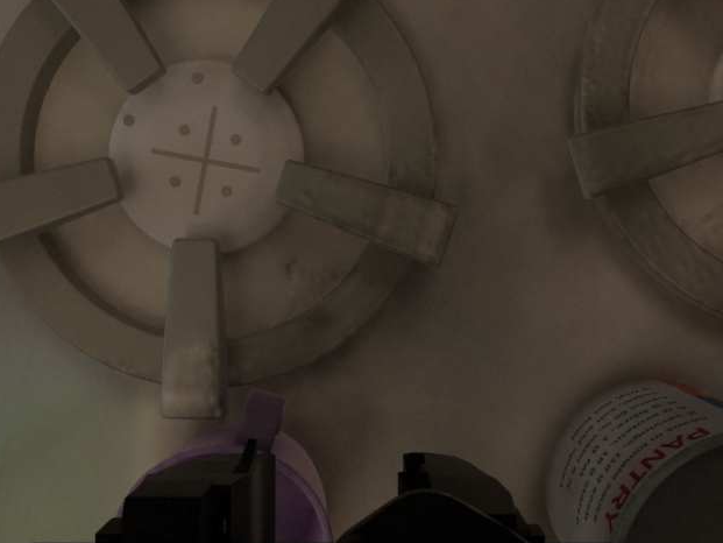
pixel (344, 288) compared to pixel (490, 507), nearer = pixel (490, 507)
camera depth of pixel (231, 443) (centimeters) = 22.2
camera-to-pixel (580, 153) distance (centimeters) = 24.1
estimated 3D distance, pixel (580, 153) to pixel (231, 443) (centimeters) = 11.6
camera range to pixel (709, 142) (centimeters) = 24.0
